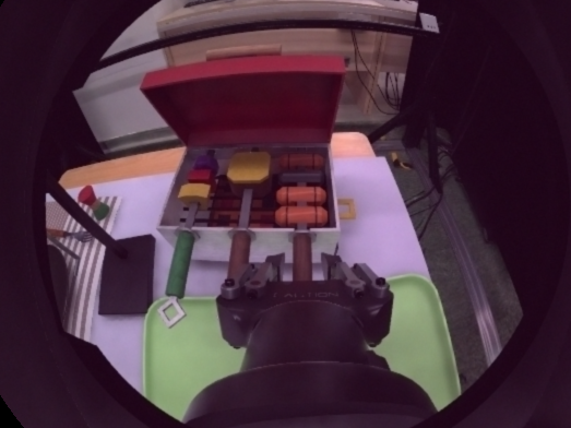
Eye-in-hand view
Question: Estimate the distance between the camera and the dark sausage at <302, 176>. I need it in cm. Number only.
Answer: 28.0

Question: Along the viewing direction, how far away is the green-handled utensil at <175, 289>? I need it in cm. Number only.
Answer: 21.2

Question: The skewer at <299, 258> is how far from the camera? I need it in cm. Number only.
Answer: 22.5

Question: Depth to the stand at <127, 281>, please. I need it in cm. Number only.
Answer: 29.1

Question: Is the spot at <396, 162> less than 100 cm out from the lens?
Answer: No.

